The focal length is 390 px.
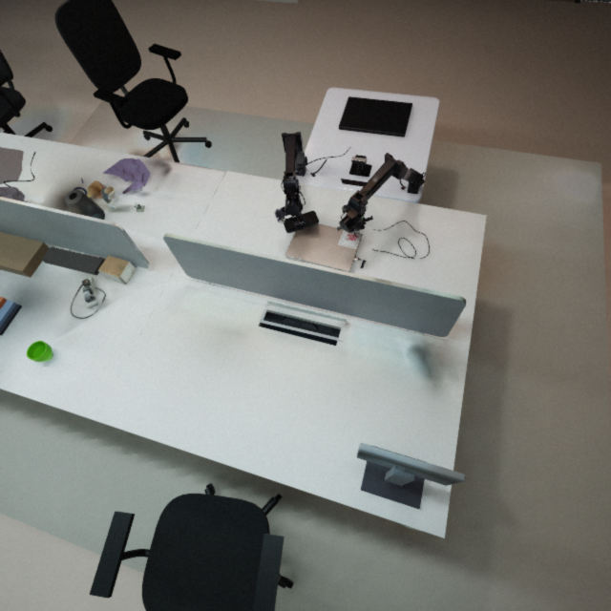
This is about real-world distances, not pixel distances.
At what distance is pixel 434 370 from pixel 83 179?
2163 mm

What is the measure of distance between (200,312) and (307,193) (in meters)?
0.845

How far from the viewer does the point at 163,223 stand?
81.34 inches

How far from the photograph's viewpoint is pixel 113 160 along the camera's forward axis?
232.3 centimetres

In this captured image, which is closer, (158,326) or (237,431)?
(237,431)

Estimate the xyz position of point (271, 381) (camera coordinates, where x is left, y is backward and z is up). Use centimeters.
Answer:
(14.0, -162.6, -31.3)

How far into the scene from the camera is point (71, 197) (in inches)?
79.27

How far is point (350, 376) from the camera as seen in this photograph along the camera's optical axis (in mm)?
1608

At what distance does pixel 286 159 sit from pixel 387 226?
0.598 m

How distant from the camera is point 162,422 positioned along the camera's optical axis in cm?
158.5

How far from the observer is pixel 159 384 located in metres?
1.660

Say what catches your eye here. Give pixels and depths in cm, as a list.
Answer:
- socket strip [88, 288]: 184.5 cm
- crumpled purple cloth [136, 173]: 224.0 cm
- green pot [36, 349]: 174.1 cm

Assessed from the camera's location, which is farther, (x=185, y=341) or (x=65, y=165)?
(x=65, y=165)

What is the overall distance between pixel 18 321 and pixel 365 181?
184.1 centimetres

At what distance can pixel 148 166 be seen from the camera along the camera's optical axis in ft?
7.469

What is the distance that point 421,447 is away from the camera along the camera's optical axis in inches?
57.61

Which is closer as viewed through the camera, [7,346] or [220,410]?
[220,410]

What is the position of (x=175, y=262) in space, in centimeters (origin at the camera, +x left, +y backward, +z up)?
(64.4, -194.5, 21.5)
